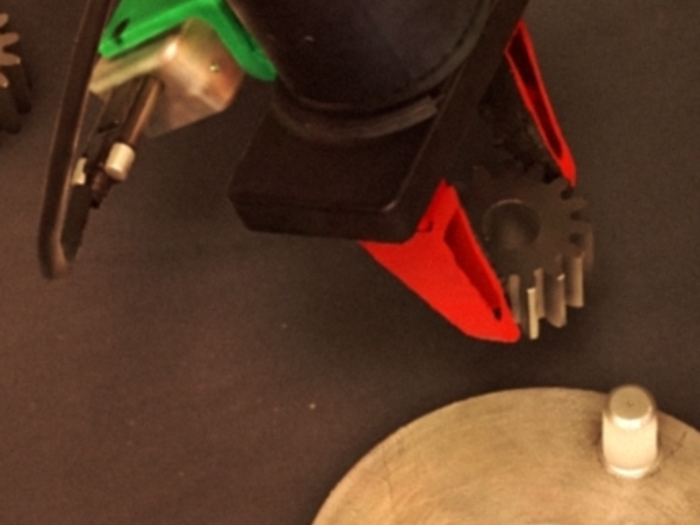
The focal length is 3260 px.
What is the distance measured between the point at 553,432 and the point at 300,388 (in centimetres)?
7.4

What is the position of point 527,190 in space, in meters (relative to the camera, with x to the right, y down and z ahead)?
(0.047, -0.019, 0.874)

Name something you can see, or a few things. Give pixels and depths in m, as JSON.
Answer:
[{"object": "silver carrier plate", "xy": [668, 504], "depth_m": 0.882}]

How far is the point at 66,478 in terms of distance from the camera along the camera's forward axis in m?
0.908

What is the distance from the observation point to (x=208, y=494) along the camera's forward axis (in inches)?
35.51

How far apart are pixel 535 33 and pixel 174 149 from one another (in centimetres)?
11.4

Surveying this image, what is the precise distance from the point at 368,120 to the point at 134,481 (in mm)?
161

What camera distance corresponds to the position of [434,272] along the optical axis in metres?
0.833

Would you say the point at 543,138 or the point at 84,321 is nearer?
the point at 543,138

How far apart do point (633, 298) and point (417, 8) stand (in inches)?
6.93

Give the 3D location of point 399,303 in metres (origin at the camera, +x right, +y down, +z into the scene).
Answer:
(0.014, 0.012, 0.930)

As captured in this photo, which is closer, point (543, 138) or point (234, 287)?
point (543, 138)

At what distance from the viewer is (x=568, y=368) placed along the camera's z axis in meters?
0.915

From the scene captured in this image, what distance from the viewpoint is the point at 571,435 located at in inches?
35.24

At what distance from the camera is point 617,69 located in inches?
38.11

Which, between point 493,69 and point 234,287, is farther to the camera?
point 234,287

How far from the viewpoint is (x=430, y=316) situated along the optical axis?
927mm

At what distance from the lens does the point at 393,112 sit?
0.791 m
